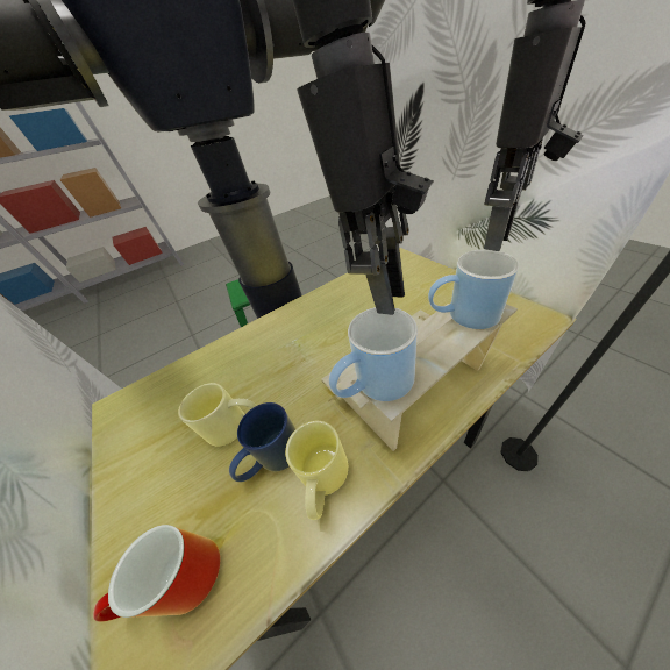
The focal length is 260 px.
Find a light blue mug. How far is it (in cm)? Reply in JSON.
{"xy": [387, 337], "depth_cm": 36.5}
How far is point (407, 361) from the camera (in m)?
0.299
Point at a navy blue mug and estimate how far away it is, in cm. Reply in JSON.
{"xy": [264, 441], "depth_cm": 48.9}
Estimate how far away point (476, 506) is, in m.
0.997
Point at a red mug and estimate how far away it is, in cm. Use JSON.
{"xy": [159, 586], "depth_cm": 35.4}
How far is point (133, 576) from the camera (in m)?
0.322
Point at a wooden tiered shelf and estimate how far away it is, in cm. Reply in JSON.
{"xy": [437, 332], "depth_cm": 42.2}
